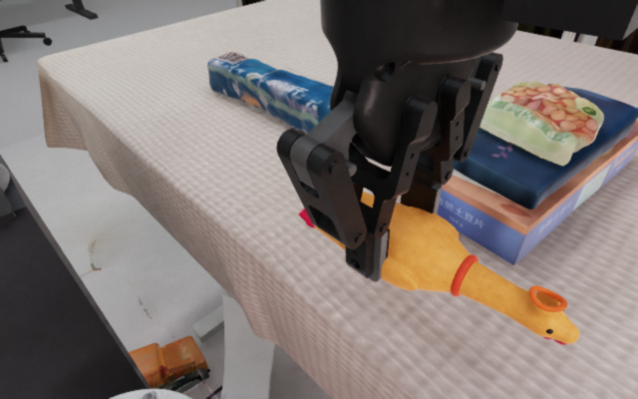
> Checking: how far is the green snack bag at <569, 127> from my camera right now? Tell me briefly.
28.1 centimetres from the camera.
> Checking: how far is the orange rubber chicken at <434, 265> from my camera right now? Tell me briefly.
20.3 centimetres from the camera.
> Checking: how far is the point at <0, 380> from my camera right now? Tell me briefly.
41.3 centimetres from the camera.
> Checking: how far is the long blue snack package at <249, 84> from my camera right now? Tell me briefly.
45.5 centimetres from the camera.
